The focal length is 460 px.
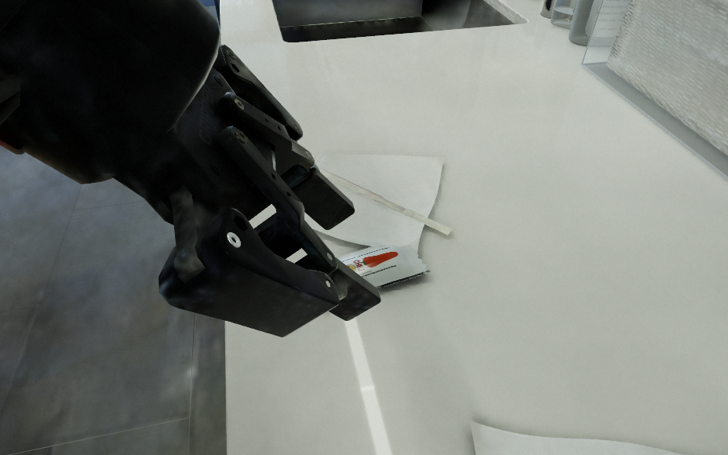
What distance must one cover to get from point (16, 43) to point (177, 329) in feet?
4.443

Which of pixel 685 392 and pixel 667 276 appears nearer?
pixel 685 392

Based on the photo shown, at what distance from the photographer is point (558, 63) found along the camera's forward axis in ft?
2.102

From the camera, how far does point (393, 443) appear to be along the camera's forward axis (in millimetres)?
258

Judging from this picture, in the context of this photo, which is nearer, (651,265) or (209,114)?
(209,114)

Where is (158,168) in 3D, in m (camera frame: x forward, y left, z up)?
(0.142, 0.063, 0.018)

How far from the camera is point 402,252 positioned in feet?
1.188

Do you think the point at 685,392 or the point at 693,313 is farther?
the point at 693,313

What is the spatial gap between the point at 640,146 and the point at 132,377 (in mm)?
1265

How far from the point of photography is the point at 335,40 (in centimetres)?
69.9

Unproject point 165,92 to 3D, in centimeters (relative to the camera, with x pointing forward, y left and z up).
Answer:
(13.3, 5.7, 3.8)

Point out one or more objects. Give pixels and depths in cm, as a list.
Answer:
- stir stick [436,225]: 38.6 cm

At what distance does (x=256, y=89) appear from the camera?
0.752 feet

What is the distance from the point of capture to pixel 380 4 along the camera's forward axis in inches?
48.40

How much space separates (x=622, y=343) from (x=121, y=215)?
5.804 feet

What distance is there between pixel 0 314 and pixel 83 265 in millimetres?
257

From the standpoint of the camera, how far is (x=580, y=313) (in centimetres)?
32.6

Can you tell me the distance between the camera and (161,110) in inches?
5.28
